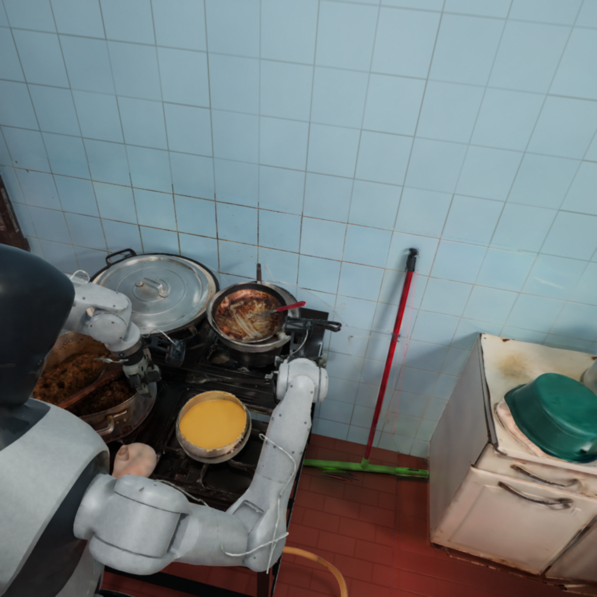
Prompt: Which object, the green upturned basin at pixel x=570, y=408 or the white cabinet door at pixel x=498, y=504, has more distance to the camera?
Response: The white cabinet door sits farther back.

Prompt: Looking at this photo, is the floor squeegee at pixel x=420, y=474 farther from the camera than the point at x=495, y=459? Write 1 for yes and 0 for no.
Response: 1

Prompt: What's the depth of the point at x=20, y=353 in this frame in m?
Response: About 0.62 metres.

Prompt: how far the black frying pan at pixel x=235, y=322 from the green upturned basin at pixel x=570, y=408
(in m)
Response: Best guess: 1.01 metres.

